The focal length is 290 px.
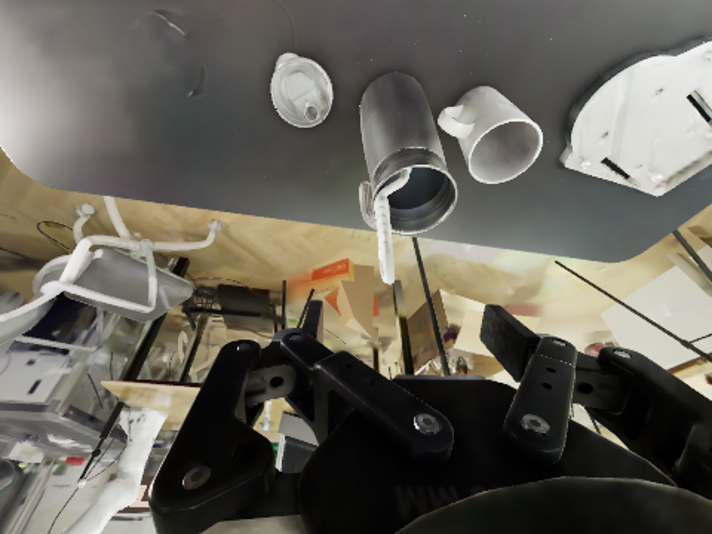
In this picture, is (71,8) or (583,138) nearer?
(71,8)

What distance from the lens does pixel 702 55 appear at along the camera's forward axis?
38.9cm

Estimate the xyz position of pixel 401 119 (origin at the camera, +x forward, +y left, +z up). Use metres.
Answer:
(0.316, -0.046, 0.158)

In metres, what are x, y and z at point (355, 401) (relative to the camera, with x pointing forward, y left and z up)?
(0.078, 0.001, -0.036)

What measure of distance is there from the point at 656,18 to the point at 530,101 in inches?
5.65

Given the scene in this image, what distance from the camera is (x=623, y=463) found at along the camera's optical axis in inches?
2.72

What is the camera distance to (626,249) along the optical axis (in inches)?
27.43

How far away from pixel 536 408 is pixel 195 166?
1.911 ft

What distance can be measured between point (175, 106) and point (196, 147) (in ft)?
0.21

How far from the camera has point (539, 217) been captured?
24.21 inches

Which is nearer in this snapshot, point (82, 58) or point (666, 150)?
point (82, 58)

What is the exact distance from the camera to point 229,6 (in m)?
0.35

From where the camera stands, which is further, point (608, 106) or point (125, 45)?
point (608, 106)

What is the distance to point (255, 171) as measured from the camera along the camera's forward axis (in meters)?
0.52

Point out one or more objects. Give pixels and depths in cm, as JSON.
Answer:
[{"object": "metal mounting plate", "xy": [669, 147], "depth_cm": 48.4}, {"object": "white mug", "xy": [496, 150], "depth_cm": 43.3}, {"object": "bottle lid", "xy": [297, 91], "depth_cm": 41.0}]

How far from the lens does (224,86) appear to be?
411 millimetres

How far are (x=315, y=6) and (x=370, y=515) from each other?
1.538 ft

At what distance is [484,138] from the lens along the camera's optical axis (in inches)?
18.04
